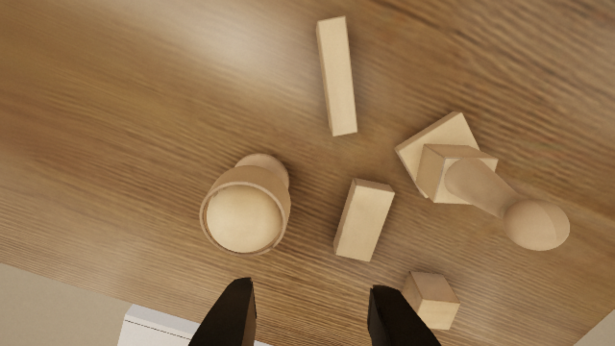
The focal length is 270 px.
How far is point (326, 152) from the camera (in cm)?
18.9
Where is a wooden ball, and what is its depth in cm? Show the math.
Pixel: (243, 219)
Opposite edges: (218, 242), (267, 193)
Apparent span = sqrt((267 - 218)**2 + (242 - 193)**2) = 69 px
Physical span ~ 3.5 cm
Distance = focal length * physical span / apparent span = 270 * 3.5 / 69 = 13.7 cm
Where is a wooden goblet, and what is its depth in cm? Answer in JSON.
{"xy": [254, 175], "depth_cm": 14.3}
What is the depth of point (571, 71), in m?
0.169
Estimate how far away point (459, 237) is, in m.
0.214
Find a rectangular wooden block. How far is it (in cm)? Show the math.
Pixel: (375, 206)
Opposite edges: (351, 258), (375, 181)
Apparent span = sqrt((375 - 351)**2 + (258 - 181)**2) = 81 px
Physical span ~ 6.2 cm
Distance = focal length * physical span / apparent span = 270 * 6.2 / 81 = 20.7 cm
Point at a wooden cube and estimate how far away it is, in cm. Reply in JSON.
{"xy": [437, 163], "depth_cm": 15.7}
